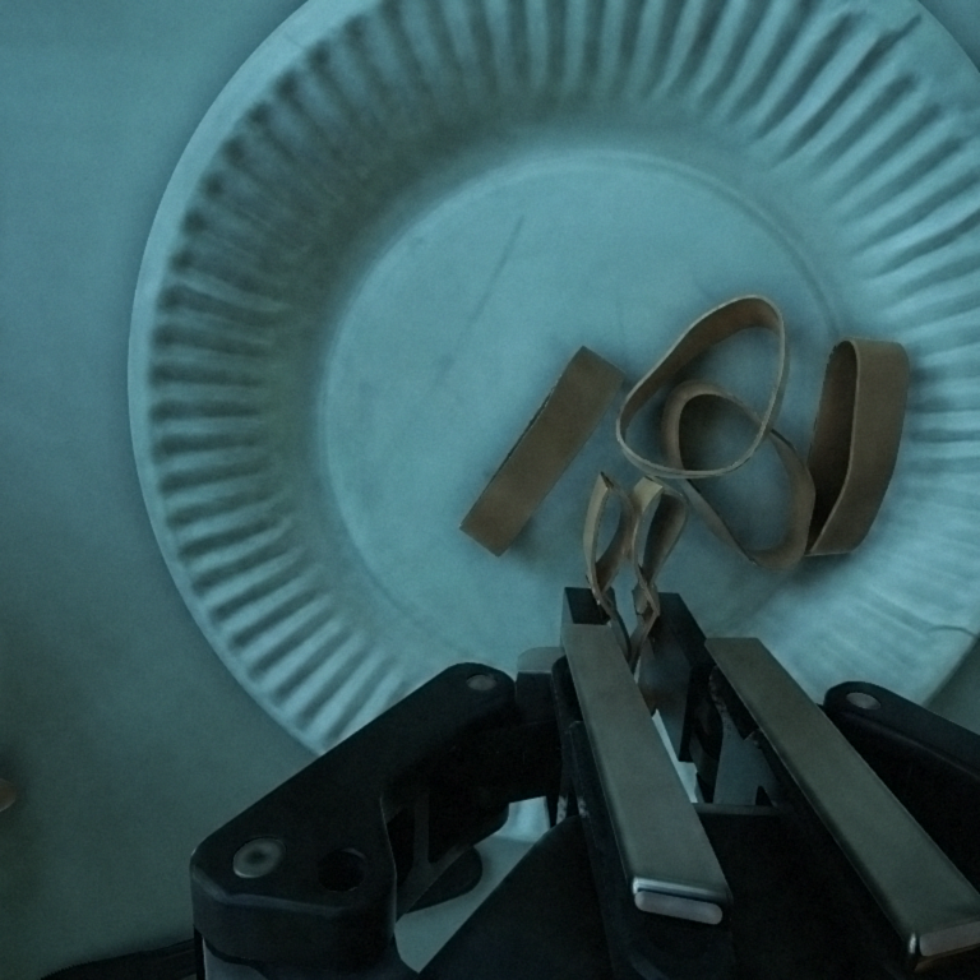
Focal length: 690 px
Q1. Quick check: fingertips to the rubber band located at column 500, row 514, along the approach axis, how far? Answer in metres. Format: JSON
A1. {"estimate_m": 0.009}

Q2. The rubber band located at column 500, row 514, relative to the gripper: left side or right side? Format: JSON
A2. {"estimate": "left"}

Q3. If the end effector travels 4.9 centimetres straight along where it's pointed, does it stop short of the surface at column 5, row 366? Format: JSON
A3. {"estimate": false}

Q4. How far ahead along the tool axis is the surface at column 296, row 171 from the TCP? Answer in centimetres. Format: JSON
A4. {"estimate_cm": 1.3}

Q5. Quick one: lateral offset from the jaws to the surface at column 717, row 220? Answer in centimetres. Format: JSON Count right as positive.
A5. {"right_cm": 2.4}

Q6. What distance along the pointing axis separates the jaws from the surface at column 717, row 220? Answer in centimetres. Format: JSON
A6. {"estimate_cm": 2.6}

